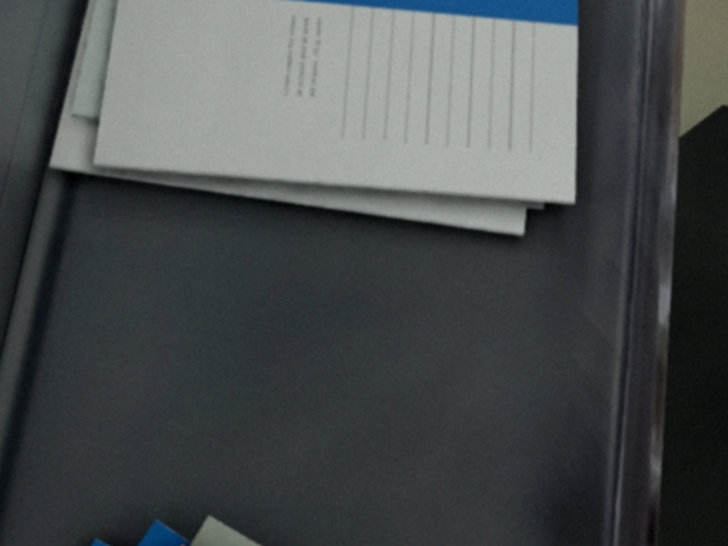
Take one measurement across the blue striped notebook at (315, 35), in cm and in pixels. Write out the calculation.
Real size ≈ 24.7 cm
Opposite edges: (115, 19), (577, 56)
Apparent size = √((577 − 115)² + (56 − 19)²) = 463 px
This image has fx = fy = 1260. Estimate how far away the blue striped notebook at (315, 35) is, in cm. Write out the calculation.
Depth = focal length × real size / apparent size = 1260 × 24.7 / 463 = 67.2 cm
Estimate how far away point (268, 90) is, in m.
0.66
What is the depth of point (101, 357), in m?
0.62
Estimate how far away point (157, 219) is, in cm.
65.1
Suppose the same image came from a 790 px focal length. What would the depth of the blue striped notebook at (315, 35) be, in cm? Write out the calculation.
Depth = focal length × real size / apparent size = 790 × 24.7 / 463 = 42.1 cm
